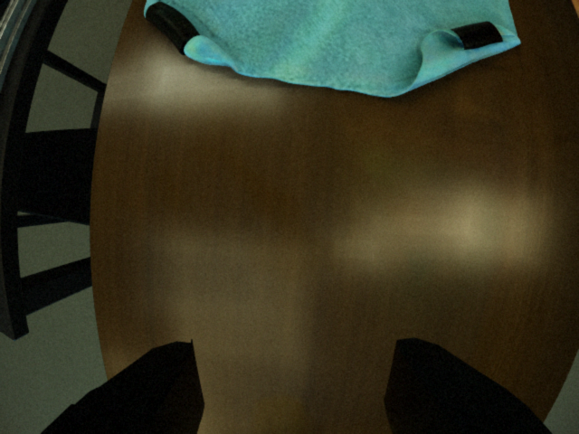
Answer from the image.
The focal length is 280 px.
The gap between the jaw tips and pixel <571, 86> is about 308mm.
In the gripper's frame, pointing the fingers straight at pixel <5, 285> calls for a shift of 226mm left and 13mm down.
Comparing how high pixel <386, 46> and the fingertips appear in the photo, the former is higher.
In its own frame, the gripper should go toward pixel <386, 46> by 56mm right and 143mm up.
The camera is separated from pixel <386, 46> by 139mm.
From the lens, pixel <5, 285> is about 134mm away.
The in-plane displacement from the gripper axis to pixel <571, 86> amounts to 252mm right and 158mm up.
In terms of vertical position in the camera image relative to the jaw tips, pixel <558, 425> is further down.
